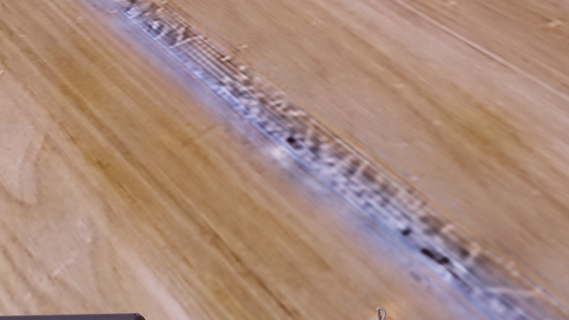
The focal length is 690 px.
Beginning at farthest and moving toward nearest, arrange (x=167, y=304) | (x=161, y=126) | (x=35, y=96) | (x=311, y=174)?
1. (x=35, y=96)
2. (x=161, y=126)
3. (x=311, y=174)
4. (x=167, y=304)

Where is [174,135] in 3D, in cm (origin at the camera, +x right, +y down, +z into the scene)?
(-4.8, -1.1, 30.6)

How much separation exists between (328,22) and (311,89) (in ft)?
0.163

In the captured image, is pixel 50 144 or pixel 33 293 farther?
pixel 50 144

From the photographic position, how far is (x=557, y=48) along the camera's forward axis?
1.037 ft

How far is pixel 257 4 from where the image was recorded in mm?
364

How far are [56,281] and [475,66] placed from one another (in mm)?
201

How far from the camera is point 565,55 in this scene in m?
0.312

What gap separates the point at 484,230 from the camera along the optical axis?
0.835ft

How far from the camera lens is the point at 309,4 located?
0.359 meters

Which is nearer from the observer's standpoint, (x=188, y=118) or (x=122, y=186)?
(x=122, y=186)

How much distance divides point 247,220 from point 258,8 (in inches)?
5.41

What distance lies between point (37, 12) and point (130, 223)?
0.545ft

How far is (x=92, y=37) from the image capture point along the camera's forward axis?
36.1 centimetres

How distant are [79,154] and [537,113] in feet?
0.652

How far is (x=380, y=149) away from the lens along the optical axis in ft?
0.942

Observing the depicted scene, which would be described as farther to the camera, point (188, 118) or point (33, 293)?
point (188, 118)

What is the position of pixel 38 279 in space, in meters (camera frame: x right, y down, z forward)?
(-0.092, 0.045, 0.263)

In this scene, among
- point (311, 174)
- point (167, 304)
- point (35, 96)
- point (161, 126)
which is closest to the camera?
point (167, 304)

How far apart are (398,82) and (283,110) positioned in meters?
0.055

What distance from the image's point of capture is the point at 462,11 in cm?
34.1

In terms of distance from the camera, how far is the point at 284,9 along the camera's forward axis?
0.359m

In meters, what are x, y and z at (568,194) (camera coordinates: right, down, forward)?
(0.109, 0.013, 0.261)
